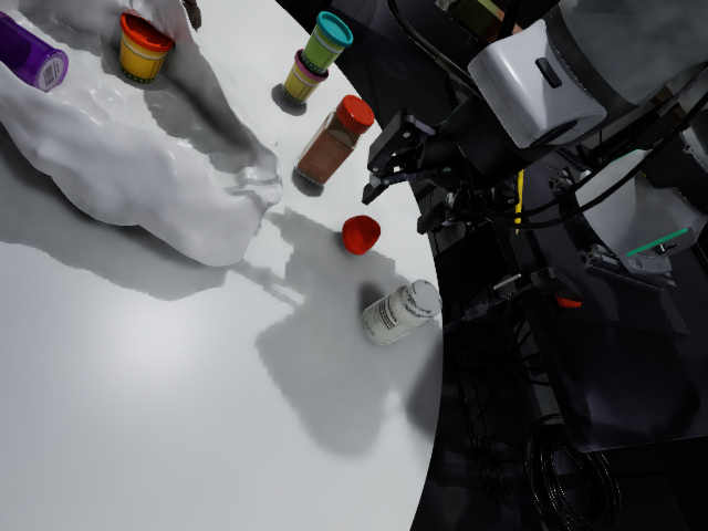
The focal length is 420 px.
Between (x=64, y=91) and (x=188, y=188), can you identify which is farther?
(x=64, y=91)

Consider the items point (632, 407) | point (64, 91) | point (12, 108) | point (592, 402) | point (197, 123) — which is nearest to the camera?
point (12, 108)

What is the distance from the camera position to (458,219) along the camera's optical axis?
1.445 ft

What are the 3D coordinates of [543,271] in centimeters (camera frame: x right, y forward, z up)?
(21.4, 49.4, -0.7)

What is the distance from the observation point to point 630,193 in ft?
2.00

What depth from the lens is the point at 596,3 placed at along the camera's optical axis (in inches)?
10.05

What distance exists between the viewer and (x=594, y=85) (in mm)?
267

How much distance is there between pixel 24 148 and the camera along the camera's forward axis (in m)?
0.27

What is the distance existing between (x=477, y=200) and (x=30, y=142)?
326 millimetres

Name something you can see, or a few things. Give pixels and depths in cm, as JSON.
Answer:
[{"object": "play dough tub", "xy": [145, 68], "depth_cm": 42.5}, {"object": "red ball", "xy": [368, 231], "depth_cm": 48.0}, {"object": "jar", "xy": [331, 132], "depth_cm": 47.1}]

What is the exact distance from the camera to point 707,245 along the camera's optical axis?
3.442 ft

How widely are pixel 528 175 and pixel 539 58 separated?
0.45 m

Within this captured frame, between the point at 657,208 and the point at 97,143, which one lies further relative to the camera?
the point at 657,208

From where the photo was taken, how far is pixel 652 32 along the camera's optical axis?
0.24 meters

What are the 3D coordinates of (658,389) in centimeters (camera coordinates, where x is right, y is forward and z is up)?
(42.7, 62.4, -17.5)

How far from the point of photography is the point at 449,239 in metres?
1.96

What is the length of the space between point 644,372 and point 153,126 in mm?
711

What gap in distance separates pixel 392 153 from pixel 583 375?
36.9cm
